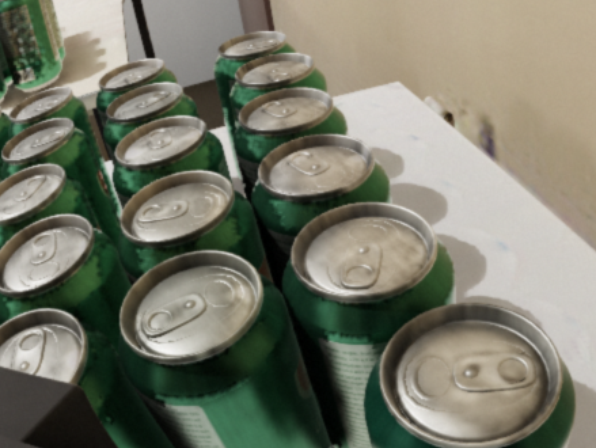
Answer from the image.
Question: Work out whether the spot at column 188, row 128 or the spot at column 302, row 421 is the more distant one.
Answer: the spot at column 188, row 128

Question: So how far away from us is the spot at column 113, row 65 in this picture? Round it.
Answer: 64 cm

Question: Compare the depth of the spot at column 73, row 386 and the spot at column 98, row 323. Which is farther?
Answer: the spot at column 98, row 323

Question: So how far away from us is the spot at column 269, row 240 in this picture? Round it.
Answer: 26 cm

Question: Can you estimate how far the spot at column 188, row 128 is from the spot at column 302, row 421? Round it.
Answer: 18 cm

